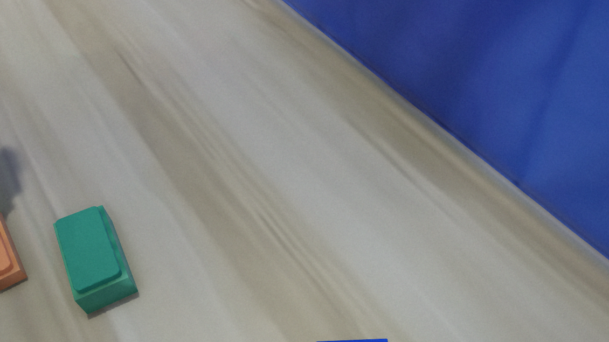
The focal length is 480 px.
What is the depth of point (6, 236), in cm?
31.6
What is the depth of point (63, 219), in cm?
30.9
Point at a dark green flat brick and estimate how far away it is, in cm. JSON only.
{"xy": [94, 271], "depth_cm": 28.7}
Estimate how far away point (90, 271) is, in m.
0.287
